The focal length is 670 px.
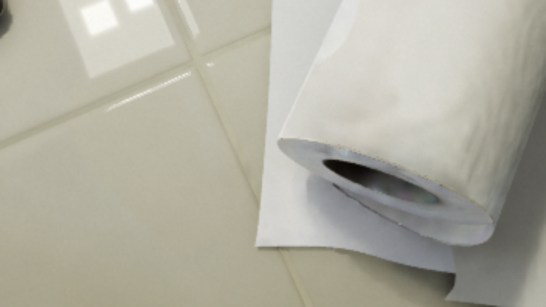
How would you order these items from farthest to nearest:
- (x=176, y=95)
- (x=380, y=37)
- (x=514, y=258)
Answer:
(x=176, y=95)
(x=514, y=258)
(x=380, y=37)

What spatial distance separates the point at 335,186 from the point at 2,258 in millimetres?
145

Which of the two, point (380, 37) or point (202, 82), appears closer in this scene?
point (380, 37)

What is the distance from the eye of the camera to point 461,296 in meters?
0.276

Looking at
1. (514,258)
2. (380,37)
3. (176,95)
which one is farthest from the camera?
(176,95)

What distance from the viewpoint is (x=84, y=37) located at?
1.014 feet

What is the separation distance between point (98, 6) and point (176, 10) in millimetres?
35

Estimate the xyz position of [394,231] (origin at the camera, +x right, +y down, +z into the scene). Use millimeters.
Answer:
(52, 33, 284)

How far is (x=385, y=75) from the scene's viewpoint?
0.722 feet

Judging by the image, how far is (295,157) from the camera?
0.265 meters

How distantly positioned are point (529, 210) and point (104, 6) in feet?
0.689

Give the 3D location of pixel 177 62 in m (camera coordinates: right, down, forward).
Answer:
(-0.043, -0.041, 0.305)

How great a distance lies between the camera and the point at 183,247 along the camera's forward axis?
28.8cm

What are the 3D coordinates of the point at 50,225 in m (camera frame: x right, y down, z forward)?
(-0.095, 0.031, 0.291)

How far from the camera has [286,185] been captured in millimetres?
289

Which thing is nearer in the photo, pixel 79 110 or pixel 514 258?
pixel 514 258

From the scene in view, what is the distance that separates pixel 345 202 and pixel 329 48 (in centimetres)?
7.4

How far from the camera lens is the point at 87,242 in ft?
0.949

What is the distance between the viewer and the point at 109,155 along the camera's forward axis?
297 mm

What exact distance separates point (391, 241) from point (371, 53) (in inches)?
3.65

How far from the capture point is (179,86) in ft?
0.994

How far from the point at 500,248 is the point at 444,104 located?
9.6cm
